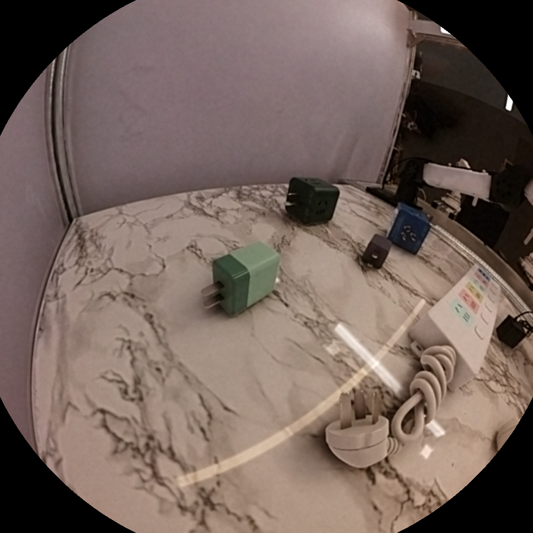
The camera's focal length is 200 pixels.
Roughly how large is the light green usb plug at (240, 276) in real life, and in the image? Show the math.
True span ≈ 5.8 cm
Edges: (213, 294), (278, 253)
Span in pixels = √((278 - 213)² + (294 - 253)²) = 77 px
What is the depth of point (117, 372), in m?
0.10
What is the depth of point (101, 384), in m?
0.09
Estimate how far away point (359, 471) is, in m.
0.07
